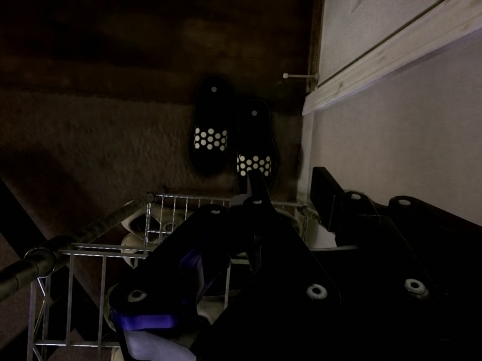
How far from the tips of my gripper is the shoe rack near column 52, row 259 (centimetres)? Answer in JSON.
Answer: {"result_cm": 23.4}
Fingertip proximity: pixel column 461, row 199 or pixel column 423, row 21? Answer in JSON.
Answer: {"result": "pixel column 461, row 199"}
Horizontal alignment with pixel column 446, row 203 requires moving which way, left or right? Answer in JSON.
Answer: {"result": "right"}
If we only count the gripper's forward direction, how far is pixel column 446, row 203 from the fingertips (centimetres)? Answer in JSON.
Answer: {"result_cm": 12.1}
